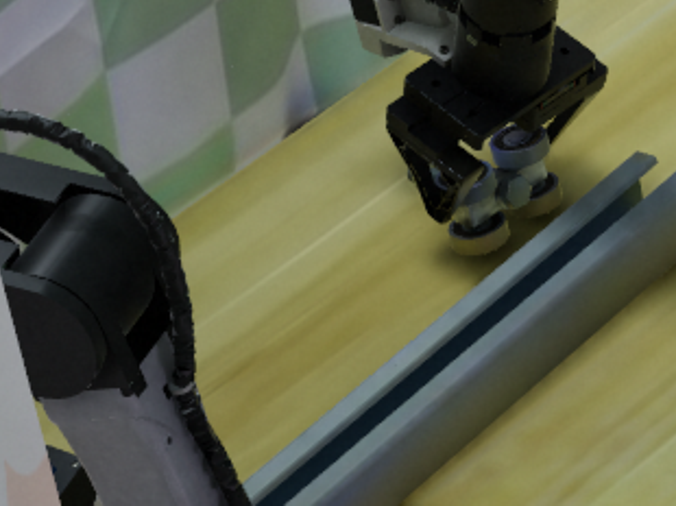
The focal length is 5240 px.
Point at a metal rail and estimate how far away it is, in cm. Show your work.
Position in the image: (620, 258)
Endpoints: (451, 306), (525, 394)
Size in pixels = sqrt((525 - 451)^2 + (394 - 306)^2) = 115 px
Actual size: about 6.6 cm
Distance = focal length * actual size / size in pixels = 5240 * 6.6 / 115 = 300.7 cm
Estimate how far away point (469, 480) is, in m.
2.922
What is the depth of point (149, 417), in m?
2.446
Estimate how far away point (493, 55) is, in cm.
301.1
